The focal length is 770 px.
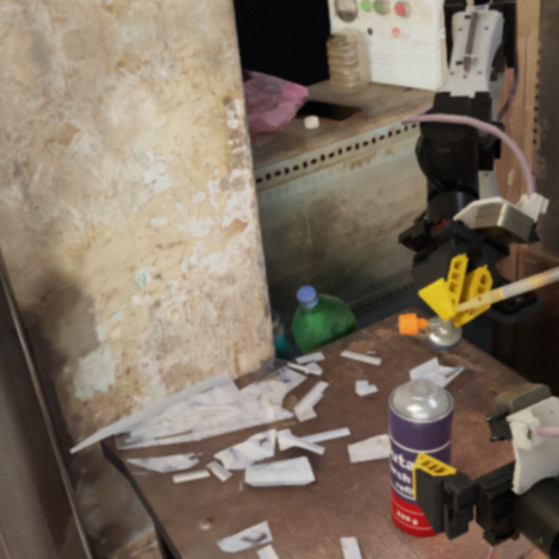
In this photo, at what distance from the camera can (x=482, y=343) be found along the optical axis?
1.280m

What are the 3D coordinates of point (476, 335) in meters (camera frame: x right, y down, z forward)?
(0.320, 0.091, 1.262)

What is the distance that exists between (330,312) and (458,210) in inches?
15.03

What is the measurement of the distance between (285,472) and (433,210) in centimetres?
35.2

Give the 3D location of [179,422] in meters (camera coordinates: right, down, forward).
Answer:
(-0.131, 0.187, 1.005)

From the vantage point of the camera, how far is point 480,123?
0.753m

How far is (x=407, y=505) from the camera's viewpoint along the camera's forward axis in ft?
2.665

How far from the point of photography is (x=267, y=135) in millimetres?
1326

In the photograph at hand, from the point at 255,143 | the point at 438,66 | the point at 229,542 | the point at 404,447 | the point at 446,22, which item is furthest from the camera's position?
the point at 438,66

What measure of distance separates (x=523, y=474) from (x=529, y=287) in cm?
17.6

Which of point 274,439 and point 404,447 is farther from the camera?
point 274,439

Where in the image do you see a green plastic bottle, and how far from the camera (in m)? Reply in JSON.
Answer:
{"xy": [309, 322], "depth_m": 1.152}

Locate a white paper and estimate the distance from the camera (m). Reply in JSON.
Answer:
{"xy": [285, 472], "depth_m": 0.912}

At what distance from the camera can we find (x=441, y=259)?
0.770 m

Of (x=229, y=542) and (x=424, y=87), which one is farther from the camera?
(x=424, y=87)

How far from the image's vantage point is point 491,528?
65.8cm

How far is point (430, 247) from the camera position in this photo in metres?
0.803

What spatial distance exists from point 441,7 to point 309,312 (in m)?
0.644

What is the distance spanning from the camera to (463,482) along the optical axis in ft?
2.131
